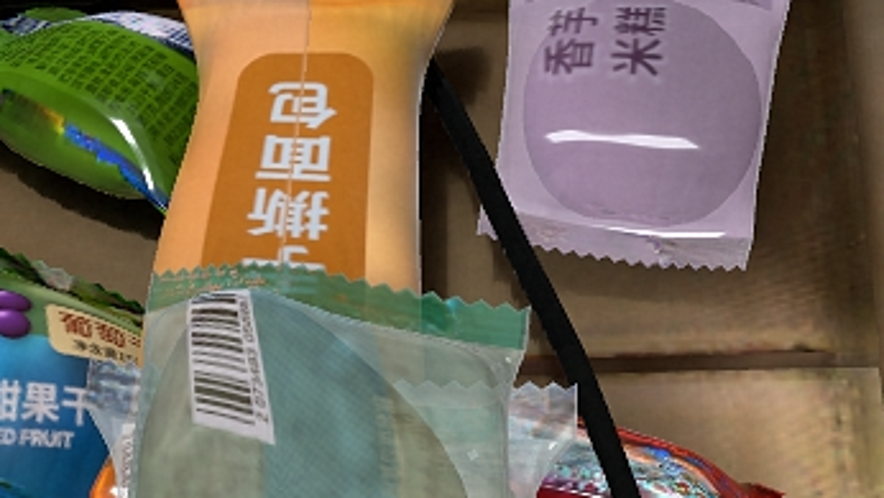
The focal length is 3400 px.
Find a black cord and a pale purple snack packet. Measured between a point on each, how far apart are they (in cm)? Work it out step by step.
Black cord: at (512, 238), depth: about 45.6 cm
Pale purple snack packet: at (624, 121), depth: about 46.7 cm
Offset across the image: about 2.2 cm
Depth offset = 46.7 - 45.6 = 1.1 cm
Distance = sqrt(offset across the image^2 + depth offset^2) = sqrt(2.2^2 + 1.1^2) = 2.5 cm
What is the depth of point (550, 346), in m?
0.464
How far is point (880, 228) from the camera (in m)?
0.450
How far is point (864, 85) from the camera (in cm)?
47.1
